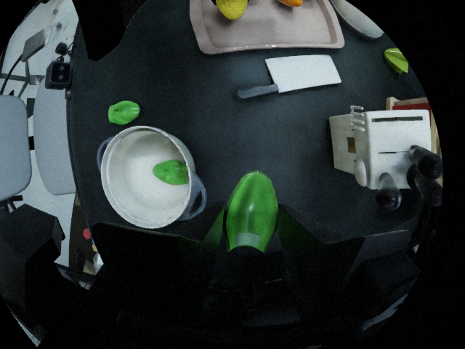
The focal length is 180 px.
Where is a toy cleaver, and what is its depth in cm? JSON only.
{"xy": [281, 71], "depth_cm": 20.2}
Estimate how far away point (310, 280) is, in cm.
6.2
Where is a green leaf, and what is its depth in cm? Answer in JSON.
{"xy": [252, 199], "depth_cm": 11.2}
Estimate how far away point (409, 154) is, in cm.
9.6
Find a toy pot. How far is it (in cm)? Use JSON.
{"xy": [125, 180], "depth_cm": 21.9}
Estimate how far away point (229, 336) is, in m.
0.026
